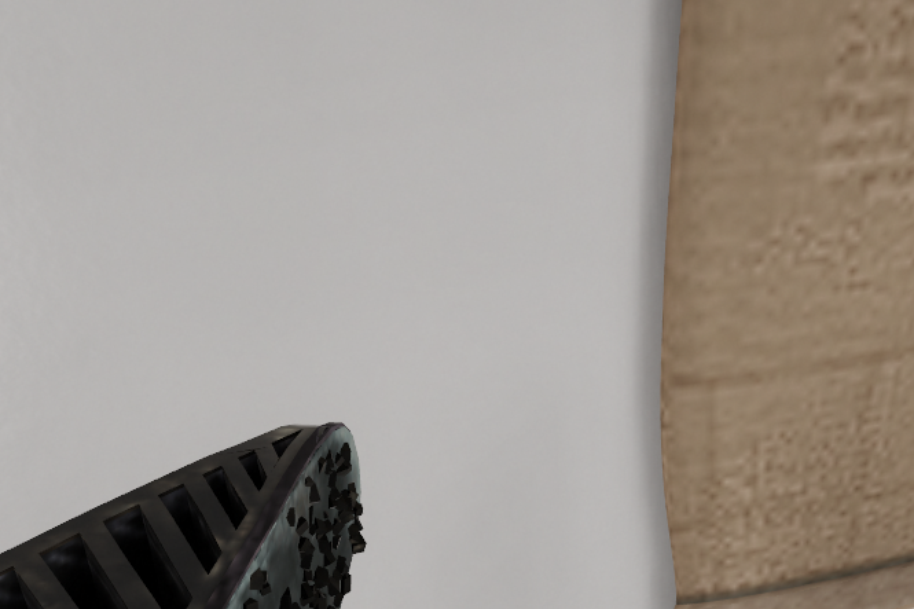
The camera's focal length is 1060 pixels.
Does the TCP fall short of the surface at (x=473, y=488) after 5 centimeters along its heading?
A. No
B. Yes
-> B
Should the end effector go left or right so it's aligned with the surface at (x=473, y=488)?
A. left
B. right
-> A
